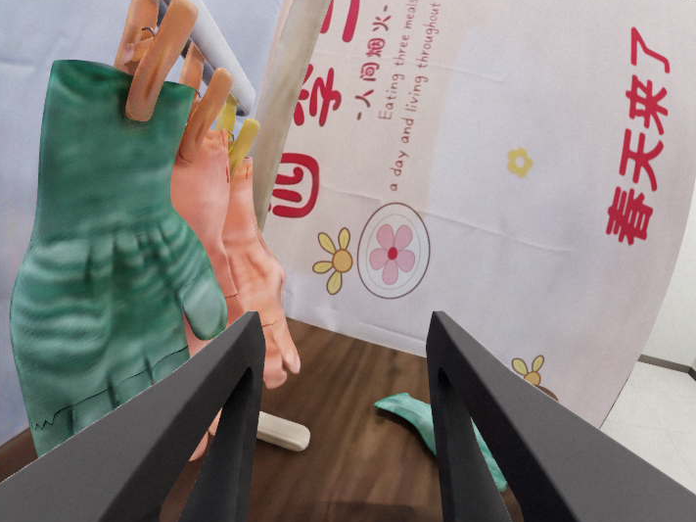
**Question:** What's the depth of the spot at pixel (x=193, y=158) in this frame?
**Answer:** 15.0 centimeters

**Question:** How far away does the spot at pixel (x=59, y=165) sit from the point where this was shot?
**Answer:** 7.6 centimeters

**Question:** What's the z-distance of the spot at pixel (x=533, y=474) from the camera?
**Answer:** 3.3 centimeters

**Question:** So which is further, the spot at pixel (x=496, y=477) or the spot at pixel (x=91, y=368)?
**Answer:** the spot at pixel (x=496, y=477)

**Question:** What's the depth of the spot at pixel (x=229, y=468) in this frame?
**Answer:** 6.7 centimeters

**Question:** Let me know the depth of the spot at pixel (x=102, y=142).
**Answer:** 8.9 centimeters

